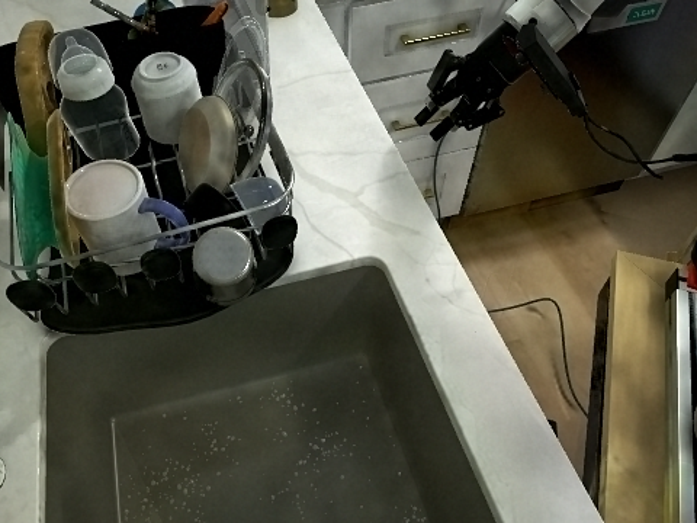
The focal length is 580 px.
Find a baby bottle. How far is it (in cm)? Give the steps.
Location: (116, 134)
Edges: (72, 135), (128, 115)
Apparent span = sqrt((128 - 72)^2 + (135 - 115)^2) = 59 px
Physical span: about 7.1 cm
Distance = focal length * physical span / apparent span = 580 * 7.1 / 59 = 69.8 cm
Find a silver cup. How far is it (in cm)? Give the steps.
Location: (218, 276)
Edges: (192, 266), (256, 266)
Apparent span = 256 - 192 = 64 px
Physical span: about 6.2 cm
Distance = focal length * physical span / apparent span = 580 * 6.2 / 64 = 56.2 cm
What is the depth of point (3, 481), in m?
0.558
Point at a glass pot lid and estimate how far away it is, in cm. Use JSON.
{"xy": [253, 92], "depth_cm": 63.6}
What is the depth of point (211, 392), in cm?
85.0
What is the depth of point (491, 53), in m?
0.783
